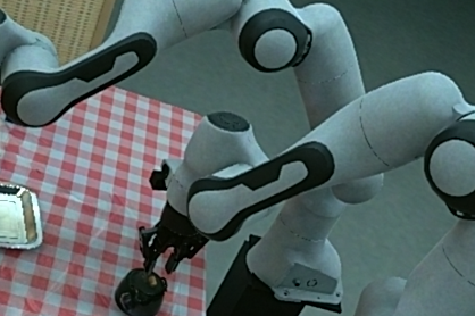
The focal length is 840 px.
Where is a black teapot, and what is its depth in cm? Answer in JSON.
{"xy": [134, 300], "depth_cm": 154.5}
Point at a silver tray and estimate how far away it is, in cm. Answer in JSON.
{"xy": [17, 223], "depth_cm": 163.7}
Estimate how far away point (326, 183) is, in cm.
116.1
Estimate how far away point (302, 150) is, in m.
1.147
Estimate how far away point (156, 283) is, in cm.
156.8
